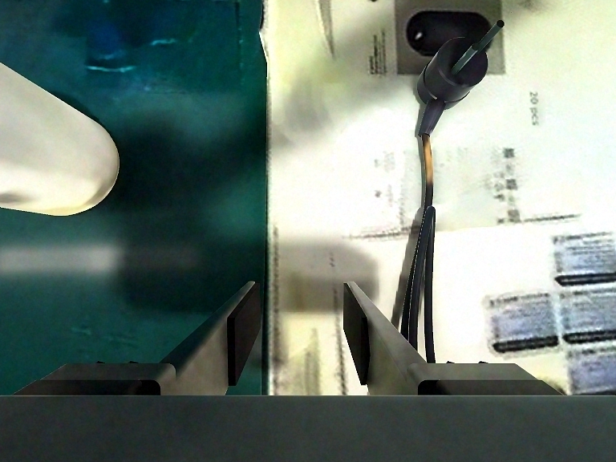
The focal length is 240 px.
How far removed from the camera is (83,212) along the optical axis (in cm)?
17.9

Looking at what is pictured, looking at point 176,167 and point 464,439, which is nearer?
point 464,439

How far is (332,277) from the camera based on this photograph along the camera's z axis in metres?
0.180

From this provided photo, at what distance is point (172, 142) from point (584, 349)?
34.6cm

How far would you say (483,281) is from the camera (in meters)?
0.184

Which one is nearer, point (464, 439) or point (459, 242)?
point (464, 439)

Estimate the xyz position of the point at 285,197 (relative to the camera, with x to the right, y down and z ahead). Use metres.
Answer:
(-0.017, -0.025, 0.182)

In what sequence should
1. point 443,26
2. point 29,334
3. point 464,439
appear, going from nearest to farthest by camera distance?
point 464,439, point 29,334, point 443,26

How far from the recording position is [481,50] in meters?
0.163

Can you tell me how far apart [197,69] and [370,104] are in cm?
13.7

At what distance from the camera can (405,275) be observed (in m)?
0.183

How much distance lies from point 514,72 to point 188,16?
0.264 m

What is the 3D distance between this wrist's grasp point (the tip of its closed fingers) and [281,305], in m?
0.033

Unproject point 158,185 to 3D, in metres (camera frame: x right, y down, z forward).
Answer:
(-0.112, -0.034, 0.183)

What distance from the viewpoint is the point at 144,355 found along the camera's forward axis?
17.4cm

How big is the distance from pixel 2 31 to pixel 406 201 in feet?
1.102

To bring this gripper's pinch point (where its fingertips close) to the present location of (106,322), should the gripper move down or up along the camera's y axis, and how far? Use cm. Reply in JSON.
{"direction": "down", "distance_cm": 2.0}

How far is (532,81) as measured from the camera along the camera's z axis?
19.7 cm

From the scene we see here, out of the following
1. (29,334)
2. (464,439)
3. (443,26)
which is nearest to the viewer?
(464,439)

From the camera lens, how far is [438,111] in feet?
0.582

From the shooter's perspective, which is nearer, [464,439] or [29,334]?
[464,439]

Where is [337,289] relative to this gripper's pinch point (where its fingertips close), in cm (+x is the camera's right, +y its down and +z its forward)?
(2.6, -0.3, 3.1)

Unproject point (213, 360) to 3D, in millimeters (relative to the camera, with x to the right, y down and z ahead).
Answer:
(-32, 44, 83)

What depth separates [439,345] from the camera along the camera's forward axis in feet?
0.590

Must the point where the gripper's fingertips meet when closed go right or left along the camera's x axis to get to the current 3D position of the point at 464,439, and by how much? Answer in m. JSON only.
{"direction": "right", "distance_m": 0.026}

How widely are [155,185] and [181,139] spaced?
40 millimetres

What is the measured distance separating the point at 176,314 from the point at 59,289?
8.5cm
